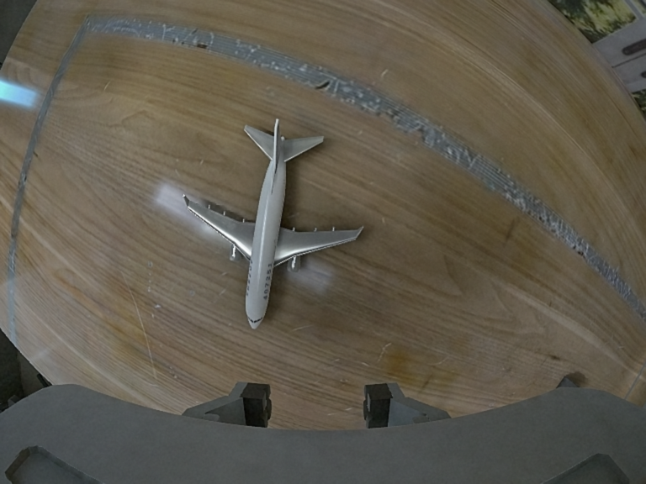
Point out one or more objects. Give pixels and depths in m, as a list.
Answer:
- toy airplane (262,254): 0.186 m

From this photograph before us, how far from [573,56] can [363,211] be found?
0.321 m

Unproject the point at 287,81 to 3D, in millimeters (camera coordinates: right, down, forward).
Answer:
(-27, -123, 191)

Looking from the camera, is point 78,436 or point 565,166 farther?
point 565,166

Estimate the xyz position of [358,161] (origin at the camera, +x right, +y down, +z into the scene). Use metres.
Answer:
(0.026, -0.059, 0.201)

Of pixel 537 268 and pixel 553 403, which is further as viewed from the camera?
pixel 537 268

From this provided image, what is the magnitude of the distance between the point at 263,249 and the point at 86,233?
18.8 cm

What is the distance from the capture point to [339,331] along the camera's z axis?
21.9 cm

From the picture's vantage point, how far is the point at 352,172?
202 mm

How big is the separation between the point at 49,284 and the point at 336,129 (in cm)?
34.6

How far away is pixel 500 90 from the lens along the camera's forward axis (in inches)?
7.55

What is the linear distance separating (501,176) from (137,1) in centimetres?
39.5

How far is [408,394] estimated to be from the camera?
9.08 inches

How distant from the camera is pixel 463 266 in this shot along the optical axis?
8.40 inches

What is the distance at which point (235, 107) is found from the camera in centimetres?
19.3

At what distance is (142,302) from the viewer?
0.214m

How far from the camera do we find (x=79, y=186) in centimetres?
19.8

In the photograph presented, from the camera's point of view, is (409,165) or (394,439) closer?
(394,439)
